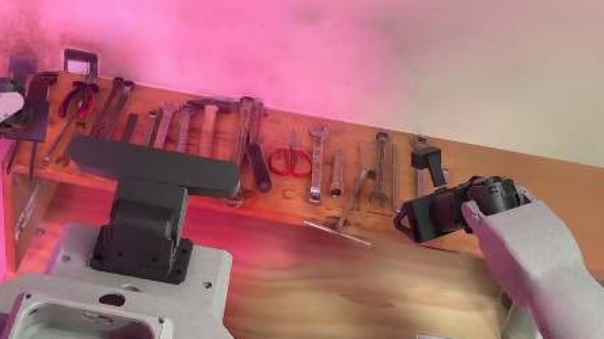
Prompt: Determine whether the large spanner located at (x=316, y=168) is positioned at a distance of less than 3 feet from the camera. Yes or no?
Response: No

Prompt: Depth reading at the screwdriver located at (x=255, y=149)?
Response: 5.8 feet

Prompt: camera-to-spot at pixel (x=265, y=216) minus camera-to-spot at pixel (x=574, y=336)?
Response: 1.6 feet

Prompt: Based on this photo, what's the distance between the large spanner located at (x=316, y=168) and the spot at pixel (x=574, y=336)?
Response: 2.2 feet

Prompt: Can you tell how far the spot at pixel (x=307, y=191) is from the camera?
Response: 5.7 feet

